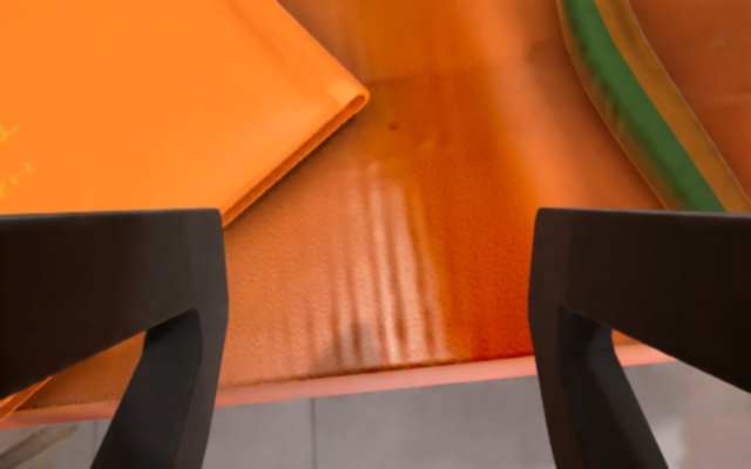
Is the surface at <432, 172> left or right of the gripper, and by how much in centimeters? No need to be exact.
right: 1
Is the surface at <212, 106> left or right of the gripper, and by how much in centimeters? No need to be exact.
left: 3
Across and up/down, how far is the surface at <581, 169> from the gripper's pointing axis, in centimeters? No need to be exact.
right: 4 and down: 1
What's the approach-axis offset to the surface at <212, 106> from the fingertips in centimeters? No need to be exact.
7
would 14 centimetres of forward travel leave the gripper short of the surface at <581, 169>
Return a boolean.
False
